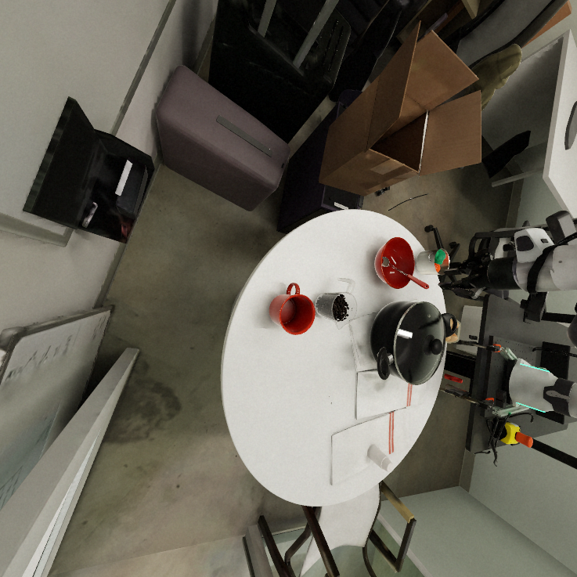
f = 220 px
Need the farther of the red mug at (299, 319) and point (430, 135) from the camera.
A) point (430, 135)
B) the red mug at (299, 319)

A)

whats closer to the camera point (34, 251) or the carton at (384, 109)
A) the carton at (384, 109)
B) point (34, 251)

B)

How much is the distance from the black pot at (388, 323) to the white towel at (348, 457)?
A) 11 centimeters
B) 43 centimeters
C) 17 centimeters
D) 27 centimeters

B)

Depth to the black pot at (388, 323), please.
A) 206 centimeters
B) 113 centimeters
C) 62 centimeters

C)

